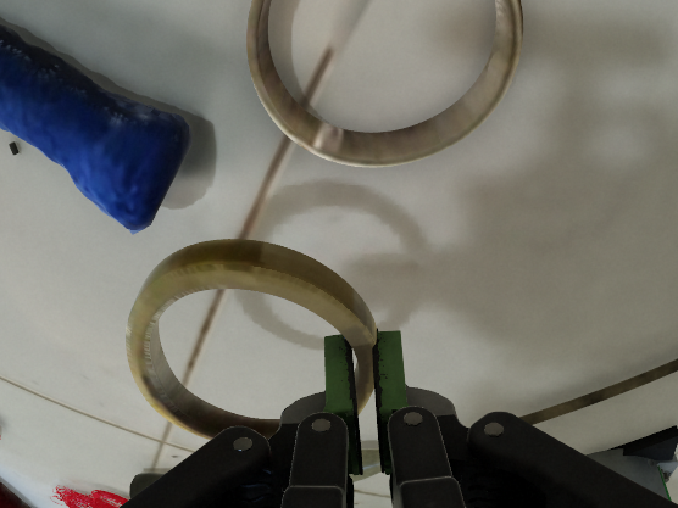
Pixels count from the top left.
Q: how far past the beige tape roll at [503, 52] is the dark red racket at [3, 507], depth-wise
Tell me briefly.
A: 26.9 centimetres behind.
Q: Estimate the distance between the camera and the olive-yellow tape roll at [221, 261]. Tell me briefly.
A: Depth: 13.0 centimetres.
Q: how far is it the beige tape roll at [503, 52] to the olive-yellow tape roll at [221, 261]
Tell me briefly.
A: Estimated: 10.6 centimetres.
